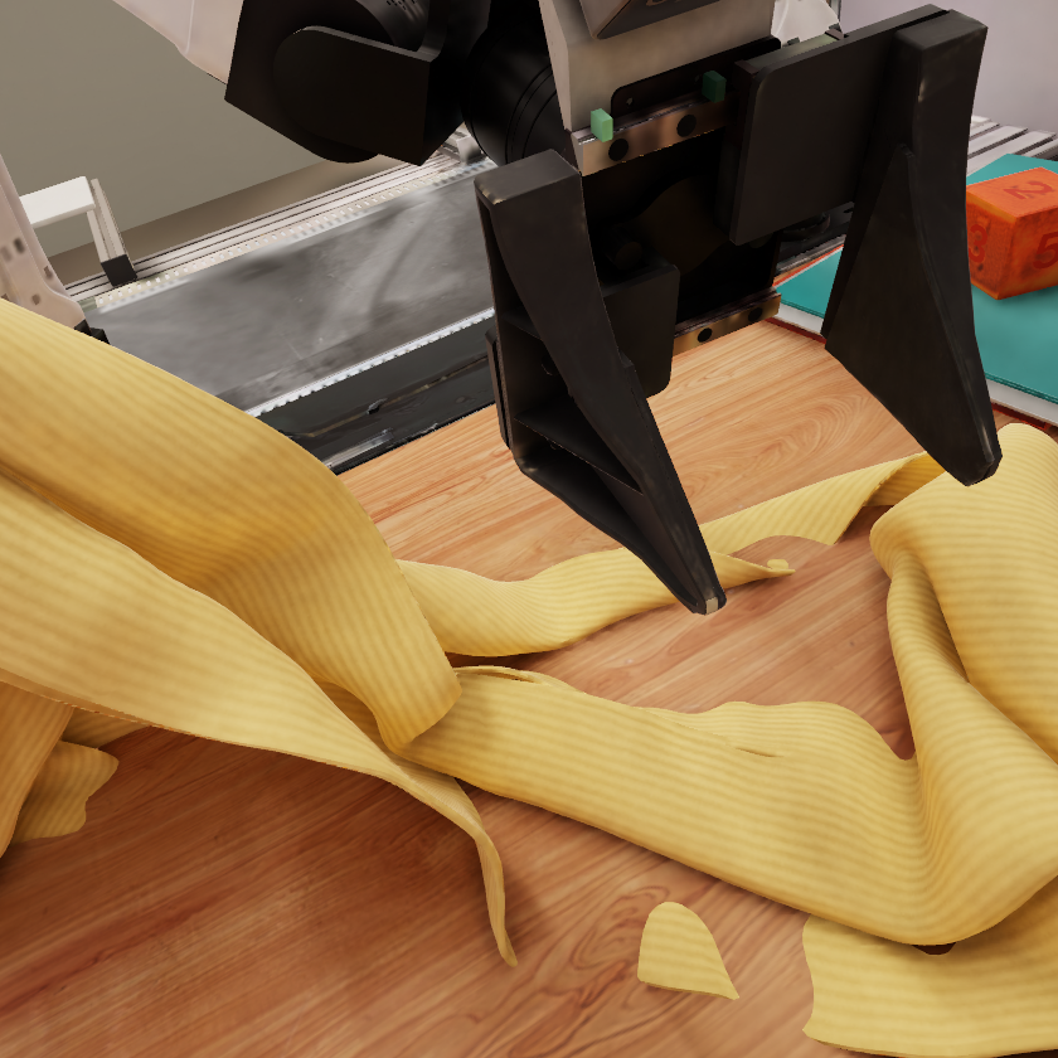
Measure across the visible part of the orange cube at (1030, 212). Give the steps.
Physical size ≈ 8.4 cm
Opposite edges: (1020, 171), (1049, 287)
Apparent size = √((1049 - 1020)² + (287 - 171)²) = 120 px
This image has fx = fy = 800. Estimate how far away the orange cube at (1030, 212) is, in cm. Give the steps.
Distance from the camera = focal length · physical size / apparent size = 800 · 8.4 / 120 = 56.0 cm
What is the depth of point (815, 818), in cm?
31.5
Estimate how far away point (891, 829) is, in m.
0.32
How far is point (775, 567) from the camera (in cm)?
43.6
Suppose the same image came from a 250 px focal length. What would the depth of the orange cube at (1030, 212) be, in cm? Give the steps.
Distance from the camera = focal length · physical size / apparent size = 250 · 8.4 / 120 = 17.5 cm
